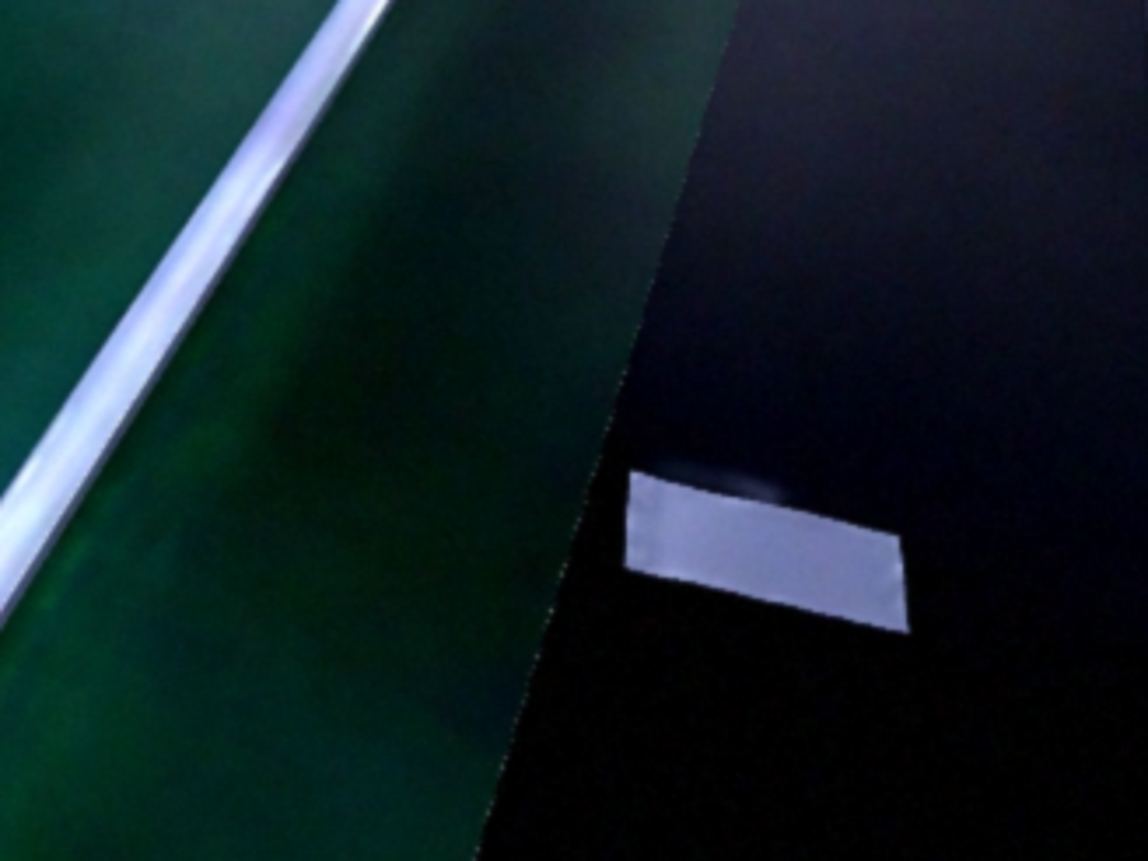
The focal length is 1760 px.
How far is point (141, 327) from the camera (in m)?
1.21
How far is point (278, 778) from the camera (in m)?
0.98
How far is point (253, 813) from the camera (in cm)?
96.4
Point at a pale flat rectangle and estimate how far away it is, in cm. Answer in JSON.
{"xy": [834, 575], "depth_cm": 115.4}
